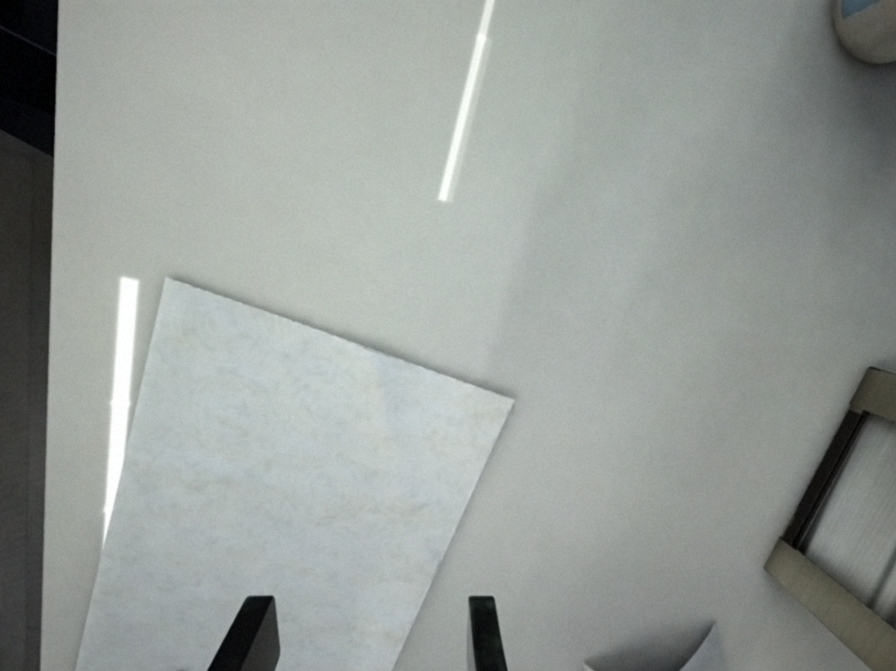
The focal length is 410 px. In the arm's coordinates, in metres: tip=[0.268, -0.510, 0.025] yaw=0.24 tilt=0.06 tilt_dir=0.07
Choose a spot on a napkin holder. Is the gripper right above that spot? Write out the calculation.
Napkin holder: at (858, 623)
Where the gripper would land: (387, 436)
Gap right in the picture ≈ 0.241 m
Gap up in the picture ≈ -0.089 m
Picture right, in the arm's axes = (cos(yaw), sin(yaw)) = (cos(0.24), sin(0.24)) = (0.971, 0.238)
Picture up, in the arm's axes = (-sin(yaw), cos(yaw)) = (-0.238, 0.971)
Move = gap right · picture right + gap up · picture up = 0.241 · (0.971, 0.238) + (-0.089) · (-0.238, 0.971) = (0.255, -0.029) m
New position = tip + move = (0.268, -0.510) + (0.255, -0.029) = (0.523, -0.539) m
Length of the move = √(0.255² + (-0.029)²) = 0.257 m
Lined up (within 0.02 m)? 0.257 ≥ 0.02, so no
